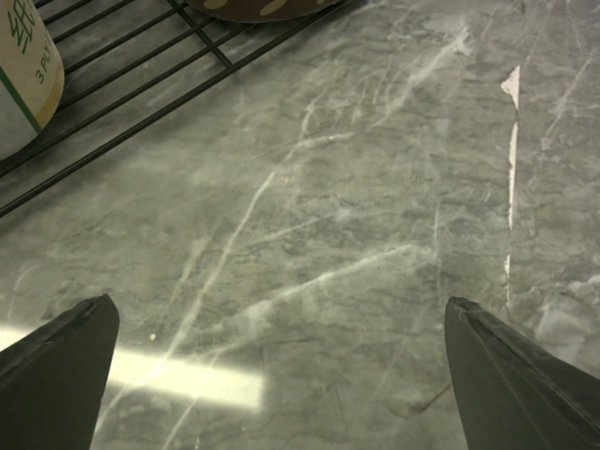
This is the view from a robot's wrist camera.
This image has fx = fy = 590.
Which one's nearer, point <110, 360> or point <491, 210>?
Answer:
point <110, 360>
Measure how far the black wire rack at <149, 24> and point <110, 360> are from each other. In millimeters, please.
Answer:
225mm
how far is it point <385, 55> to point <556, 226>
In millimeters, please.
Answer:
130mm
Estimate depth: point <86, 168>. In millimeters, please.
Answer:
297mm
How far into the scene is the black wire rack at <149, 24>, counting from the camera in millimeters?
Answer:
315mm
Estimate the distance between the camera and point <556, 226>. In millimeters, please.
Answer:
293mm
How far into the scene is point <374, 183>, counting from the camera in millimeters?
Answer:
299mm
